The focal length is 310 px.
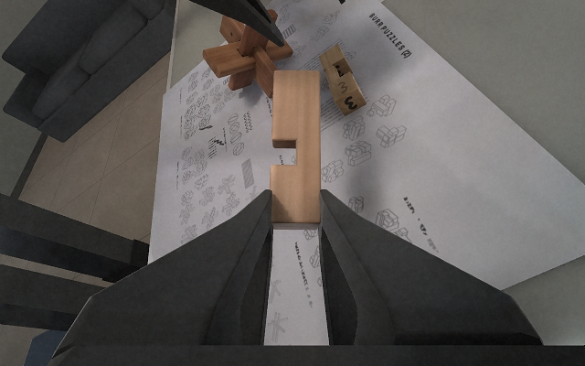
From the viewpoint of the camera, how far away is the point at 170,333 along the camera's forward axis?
39mm

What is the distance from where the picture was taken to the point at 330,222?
0.283 ft

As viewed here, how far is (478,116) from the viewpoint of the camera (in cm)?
18.0

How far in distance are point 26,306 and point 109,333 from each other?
1.618ft

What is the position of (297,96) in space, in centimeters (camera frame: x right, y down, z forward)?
(0.2, -3.4, 12.2)

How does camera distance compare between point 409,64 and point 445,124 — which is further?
point 409,64

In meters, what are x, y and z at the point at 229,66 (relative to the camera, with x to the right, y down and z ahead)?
(-0.056, -0.104, 0.279)

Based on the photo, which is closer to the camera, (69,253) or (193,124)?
(193,124)

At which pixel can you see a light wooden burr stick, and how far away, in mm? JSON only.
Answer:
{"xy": [301, 120], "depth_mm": 119}

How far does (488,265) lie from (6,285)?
20.23 inches

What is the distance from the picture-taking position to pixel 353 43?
27.6 centimetres

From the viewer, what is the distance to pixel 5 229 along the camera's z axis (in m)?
0.417

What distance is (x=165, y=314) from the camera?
4.1 centimetres

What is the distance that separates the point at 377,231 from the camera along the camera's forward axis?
0.070 meters

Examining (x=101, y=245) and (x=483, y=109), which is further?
(x=101, y=245)

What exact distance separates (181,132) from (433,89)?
0.950 feet

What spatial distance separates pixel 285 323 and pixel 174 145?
10.53 inches

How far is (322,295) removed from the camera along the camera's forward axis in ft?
0.601
